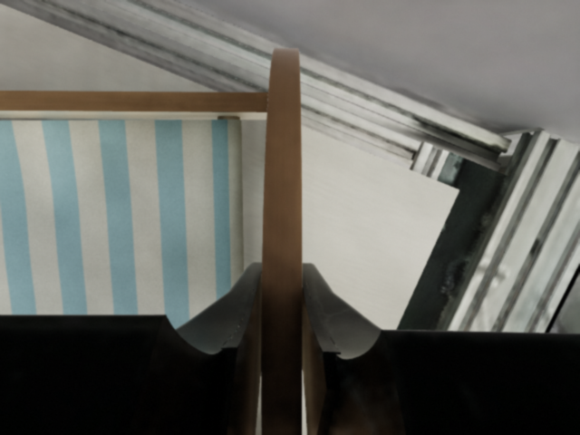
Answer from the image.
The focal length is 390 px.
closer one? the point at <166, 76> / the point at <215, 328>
The point at <215, 328>.
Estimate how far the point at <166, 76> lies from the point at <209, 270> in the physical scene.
18.9 centimeters.
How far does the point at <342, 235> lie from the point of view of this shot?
37.1 centimeters.
